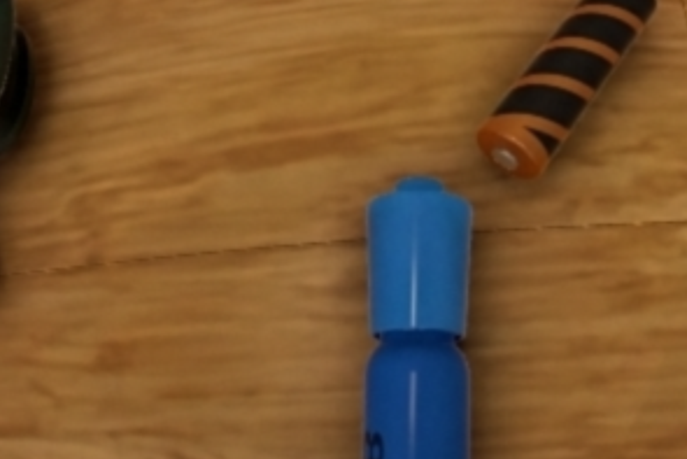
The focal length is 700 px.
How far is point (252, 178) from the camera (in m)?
0.133
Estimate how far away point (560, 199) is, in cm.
13.2
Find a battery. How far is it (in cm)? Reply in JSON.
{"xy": [569, 75], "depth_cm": 12.1}
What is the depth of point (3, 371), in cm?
12.6
